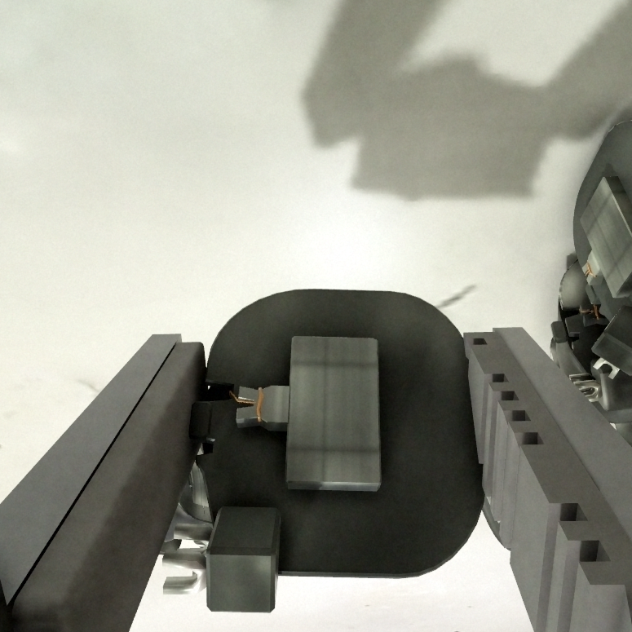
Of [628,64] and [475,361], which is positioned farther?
[628,64]

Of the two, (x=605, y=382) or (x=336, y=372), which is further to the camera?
(x=605, y=382)

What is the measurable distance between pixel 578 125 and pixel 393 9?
3.9 cm

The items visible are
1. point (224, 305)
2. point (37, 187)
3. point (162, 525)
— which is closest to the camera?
point (162, 525)

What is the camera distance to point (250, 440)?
71mm

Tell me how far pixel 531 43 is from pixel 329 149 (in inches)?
1.47

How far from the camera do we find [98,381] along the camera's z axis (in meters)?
0.176

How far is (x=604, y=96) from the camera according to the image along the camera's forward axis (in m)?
0.110

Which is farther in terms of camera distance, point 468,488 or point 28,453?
point 28,453

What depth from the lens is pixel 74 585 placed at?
0.041 metres

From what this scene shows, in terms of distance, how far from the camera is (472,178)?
123 millimetres

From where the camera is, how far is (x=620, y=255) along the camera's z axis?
0.348ft

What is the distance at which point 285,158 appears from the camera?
12.0cm

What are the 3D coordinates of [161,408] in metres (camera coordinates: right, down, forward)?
(-0.015, 0.009, 0.062)

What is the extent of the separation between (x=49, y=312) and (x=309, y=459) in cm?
10.9

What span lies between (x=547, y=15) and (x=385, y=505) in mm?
78

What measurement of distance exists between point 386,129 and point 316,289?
1.86 inches

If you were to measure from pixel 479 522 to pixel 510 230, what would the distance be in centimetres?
14.9

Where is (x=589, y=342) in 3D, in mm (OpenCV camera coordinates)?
(52, 5, 124)

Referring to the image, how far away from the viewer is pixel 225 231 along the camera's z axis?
0.134 metres

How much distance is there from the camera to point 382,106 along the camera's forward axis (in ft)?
0.367

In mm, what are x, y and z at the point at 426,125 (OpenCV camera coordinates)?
(19, -33, 115)

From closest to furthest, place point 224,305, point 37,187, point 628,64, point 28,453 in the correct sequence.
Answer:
point 628,64 → point 37,187 → point 224,305 → point 28,453
